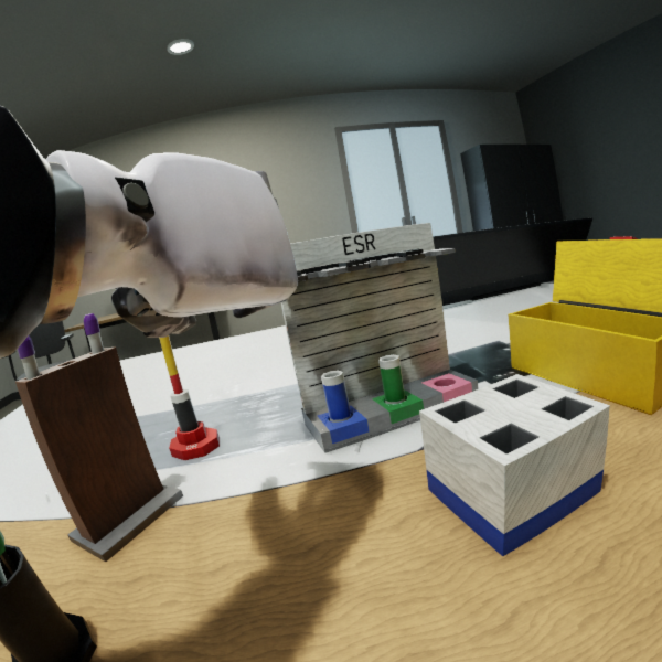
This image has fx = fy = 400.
(1) The dark brown holder at [89, 473] from the bin at [612, 327], distance?
A. 54 centimetres
B. 98 centimetres
C. 29 centimetres
D. 16 centimetres
Solution: A
(2) please estimate depth for the bin at [612, 327]
A. 60 centimetres
B. 95 centimetres
C. 38 centimetres
D. 24 centimetres
Solution: C
(3) Depth to the spot at pixel [22, 576], please.
A. 13 centimetres
B. 20 centimetres
Solution: A
(4) Out of the dark brown holder at [89, 473] and the block at [489, 471], which is closer in?
A. the block
B. the dark brown holder
Solution: A
